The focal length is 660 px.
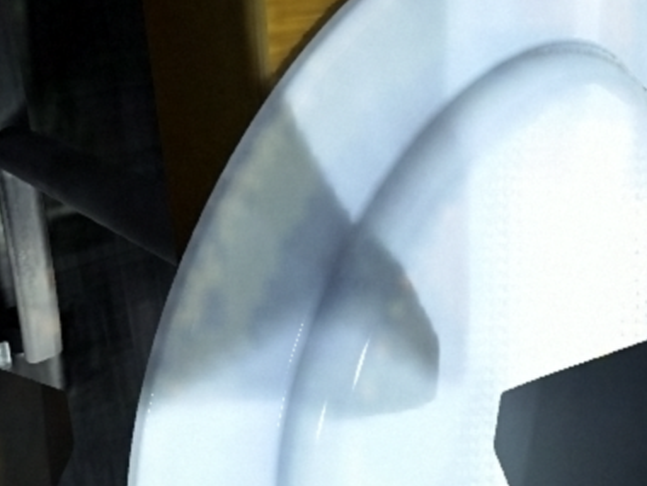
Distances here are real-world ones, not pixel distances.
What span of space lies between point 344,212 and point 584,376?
0.041 metres

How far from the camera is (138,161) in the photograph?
940 millimetres

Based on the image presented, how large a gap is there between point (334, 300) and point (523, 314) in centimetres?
5.1

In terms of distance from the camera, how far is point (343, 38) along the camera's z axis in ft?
0.305

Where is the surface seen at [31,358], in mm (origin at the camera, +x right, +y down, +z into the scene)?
(-363, 144, 798)

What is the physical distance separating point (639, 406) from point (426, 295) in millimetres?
44

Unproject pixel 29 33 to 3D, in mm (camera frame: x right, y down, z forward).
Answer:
(-363, -259, 797)

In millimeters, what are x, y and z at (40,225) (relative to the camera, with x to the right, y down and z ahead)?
(-321, -19, 728)

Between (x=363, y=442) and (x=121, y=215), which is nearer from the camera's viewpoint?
(x=363, y=442)

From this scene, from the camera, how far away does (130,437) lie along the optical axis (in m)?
1.053

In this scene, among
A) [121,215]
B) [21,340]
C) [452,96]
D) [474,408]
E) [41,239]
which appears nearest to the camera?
[452,96]

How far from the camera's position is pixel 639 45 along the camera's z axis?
15.3 centimetres

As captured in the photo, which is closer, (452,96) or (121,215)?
(452,96)

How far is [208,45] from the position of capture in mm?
94

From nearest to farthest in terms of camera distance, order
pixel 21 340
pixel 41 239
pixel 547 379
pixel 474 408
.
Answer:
pixel 547 379 < pixel 474 408 < pixel 41 239 < pixel 21 340

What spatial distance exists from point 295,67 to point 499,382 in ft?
0.261

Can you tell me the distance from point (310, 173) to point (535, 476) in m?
0.053

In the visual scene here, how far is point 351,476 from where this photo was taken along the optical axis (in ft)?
0.353

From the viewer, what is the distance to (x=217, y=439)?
9.6cm

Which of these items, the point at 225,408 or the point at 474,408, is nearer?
the point at 225,408

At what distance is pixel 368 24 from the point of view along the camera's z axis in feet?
0.314

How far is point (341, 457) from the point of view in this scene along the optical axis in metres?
0.105
